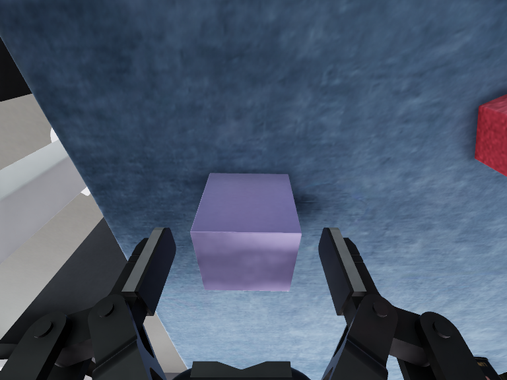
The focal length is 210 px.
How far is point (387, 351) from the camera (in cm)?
6.7
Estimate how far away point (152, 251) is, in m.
0.099
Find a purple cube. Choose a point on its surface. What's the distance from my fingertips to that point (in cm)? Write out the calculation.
Where the fingertips would meet: pixel (247, 230), depth ≈ 12.5 cm
Purple cube: pixel (254, 245), depth ≈ 9.7 cm
Forward = object depth - fingertip depth = 9.7 - 12.5 = -2.8 cm
Right of the fingertips ≈ 0.4 cm
Down from the fingertips ≈ 0.2 cm
Straight-line distance = √(forward² + right² + down²) = √((-2.8)² + 0.4² + 0.2²) = 2.8 cm
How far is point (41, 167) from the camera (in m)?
0.381
